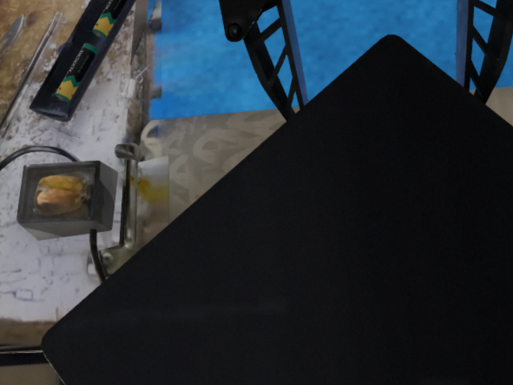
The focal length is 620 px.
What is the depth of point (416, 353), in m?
0.189
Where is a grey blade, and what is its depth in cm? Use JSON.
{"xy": [3, 43], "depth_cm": 45.5}
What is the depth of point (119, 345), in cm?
19.9
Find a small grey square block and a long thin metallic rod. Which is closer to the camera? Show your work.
Small grey square block: at (59, 191), depth ≈ 38.1 cm
Long thin metallic rod: at (41, 49), depth ≈ 44.9 cm
Compare the depths: 38.1 < 44.9
Answer: small grey square block
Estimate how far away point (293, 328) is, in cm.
19.5
